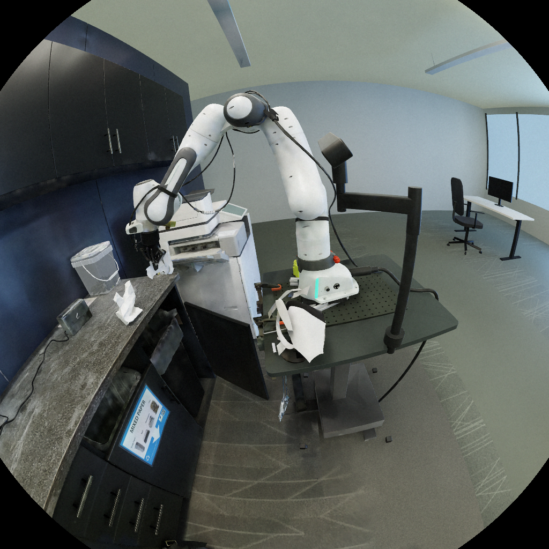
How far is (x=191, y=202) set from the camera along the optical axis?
1277 millimetres

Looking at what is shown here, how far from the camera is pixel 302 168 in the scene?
0.57 m

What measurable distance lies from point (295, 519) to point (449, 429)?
0.97 m

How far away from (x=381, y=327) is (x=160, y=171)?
93.06 inches

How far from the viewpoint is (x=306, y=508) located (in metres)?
0.67

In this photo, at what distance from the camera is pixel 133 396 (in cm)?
64.8

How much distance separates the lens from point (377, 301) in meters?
0.75

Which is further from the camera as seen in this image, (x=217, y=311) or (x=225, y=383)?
(x=217, y=311)

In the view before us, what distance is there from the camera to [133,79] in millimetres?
933

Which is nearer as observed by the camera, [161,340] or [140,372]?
[140,372]

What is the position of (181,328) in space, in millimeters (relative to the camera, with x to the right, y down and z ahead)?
(-567, 328, 1281)

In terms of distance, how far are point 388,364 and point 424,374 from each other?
0.28 meters

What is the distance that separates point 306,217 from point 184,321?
1006 mm

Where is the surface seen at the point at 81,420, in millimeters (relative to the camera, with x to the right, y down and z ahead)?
(-531, 402, 369)

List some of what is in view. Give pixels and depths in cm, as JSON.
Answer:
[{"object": "bin cabinet door", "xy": [161, 440], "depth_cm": 71.0}, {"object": "white tissue", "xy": [163, 265], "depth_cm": 86.3}, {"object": "drawer", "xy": [119, 479], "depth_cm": 40.4}, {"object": "clear bucket", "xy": [102, 273], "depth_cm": 97.5}]

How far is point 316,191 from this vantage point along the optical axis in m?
0.56

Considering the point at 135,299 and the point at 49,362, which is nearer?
the point at 49,362

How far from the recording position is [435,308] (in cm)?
65.5
